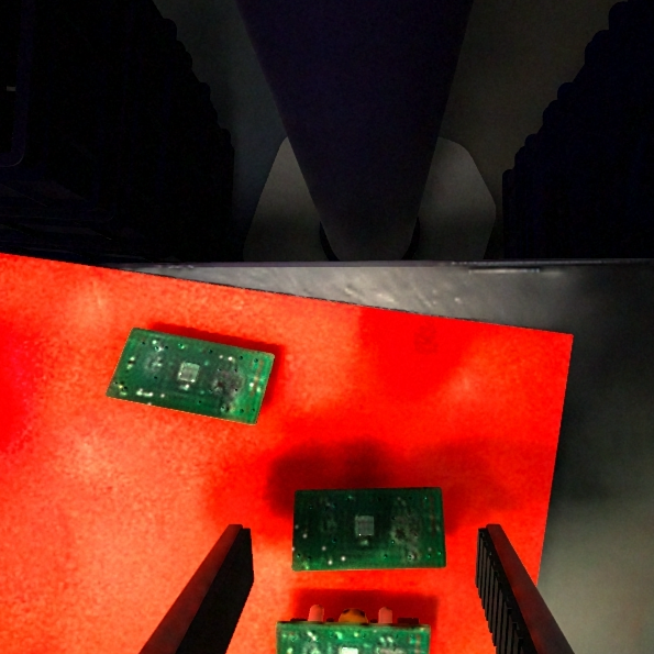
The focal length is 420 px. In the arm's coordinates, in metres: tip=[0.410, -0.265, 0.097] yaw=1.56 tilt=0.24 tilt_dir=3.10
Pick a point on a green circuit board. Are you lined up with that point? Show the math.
Green circuit board: pixel (333, 534)
Where the gripper would land: (366, 520)
Offset right in the image ≈ -0.012 m
Offset up in the image ≈ -0.005 m
Image right, in the arm's axes = (cos(yaw), sin(yaw)) = (cos(1.56), sin(1.56)) = (0.011, 1.000)
Image up, in the arm's axes = (-sin(yaw), cos(yaw)) = (-1.000, 0.011)
Move = offset right × image right + offset up × image up = -0.012 × (0.011, 1.000) + (-0.005) × (-1.000, 0.011) = (0.005, -0.012) m
New position = tip + move = (0.410, -0.265) + (0.005, -0.012) = (0.415, -0.277) m
Distance to move = √(0.005² + (-0.012)²) = 0.013 m
Lined up (within 0.02 m)? 0.013 < 0.02, so yes
